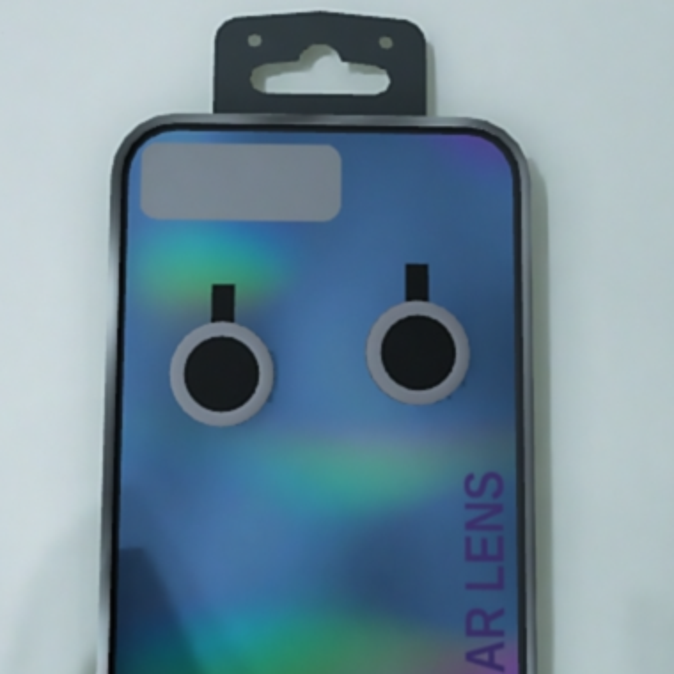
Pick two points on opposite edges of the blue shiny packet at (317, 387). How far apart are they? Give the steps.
Physical size: about 5.5 cm
Endpoints: (104, 387), (533, 387)
Apparent size = 533 - 104 = 429 px
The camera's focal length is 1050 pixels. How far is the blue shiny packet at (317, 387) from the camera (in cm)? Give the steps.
Depth = focal length * physical size / apparent size = 1050 * 5.5 / 429 = 13.5 cm
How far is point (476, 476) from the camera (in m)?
0.133
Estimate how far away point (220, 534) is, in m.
0.132
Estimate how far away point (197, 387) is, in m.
0.133
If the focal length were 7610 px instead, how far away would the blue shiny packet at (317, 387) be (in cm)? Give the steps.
Depth = focal length * physical size / apparent size = 7610 * 5.5 / 429 = 97.6 cm
